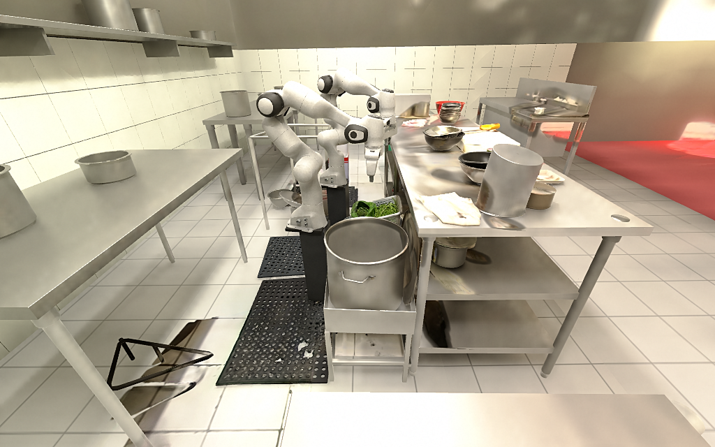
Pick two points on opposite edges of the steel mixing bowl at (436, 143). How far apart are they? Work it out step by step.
True span ~ 19.4 cm
Edges: (426, 142), (461, 140)
Span in the image = sqrt((461 - 426)**2 + (142 - 140)**2) = 35 px
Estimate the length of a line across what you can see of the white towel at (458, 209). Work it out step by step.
True span ~ 19.7 cm
Edges: (423, 204), (479, 212)
Span in the image = sqrt((479 - 423)**2 + (212 - 204)**2) = 57 px
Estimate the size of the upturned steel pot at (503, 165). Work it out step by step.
True span ~ 24.7 cm
Edges: (497, 217), (520, 146)
Span in the image = sqrt((520 - 497)**2 + (217 - 146)**2) = 75 px
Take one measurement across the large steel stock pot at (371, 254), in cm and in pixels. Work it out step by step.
True span ~ 32.0 cm
Edges: (327, 262), (404, 264)
Span in the image = sqrt((404 - 327)**2 + (264 - 262)**2) = 77 px
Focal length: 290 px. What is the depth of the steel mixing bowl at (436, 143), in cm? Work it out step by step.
Depth = focal length * true span / span in the image = 290 * 19.4 / 35 = 160.7 cm
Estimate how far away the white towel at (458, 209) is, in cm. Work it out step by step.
Depth = focal length * true span / span in the image = 290 * 19.7 / 57 = 100.2 cm
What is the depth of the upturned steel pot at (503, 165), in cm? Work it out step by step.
Depth = focal length * true span / span in the image = 290 * 24.7 / 75 = 95.5 cm
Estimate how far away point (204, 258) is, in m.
2.252
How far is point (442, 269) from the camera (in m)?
1.292
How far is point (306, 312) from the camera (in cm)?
175.7
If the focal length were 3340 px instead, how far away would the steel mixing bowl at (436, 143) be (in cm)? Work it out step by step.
Depth = focal length * true span / span in the image = 3340 * 19.4 / 35 = 1851.3 cm
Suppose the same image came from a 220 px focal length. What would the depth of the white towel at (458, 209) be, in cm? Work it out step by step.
Depth = focal length * true span / span in the image = 220 * 19.7 / 57 = 76.0 cm
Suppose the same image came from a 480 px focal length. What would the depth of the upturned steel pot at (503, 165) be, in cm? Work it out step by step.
Depth = focal length * true span / span in the image = 480 * 24.7 / 75 = 158.1 cm
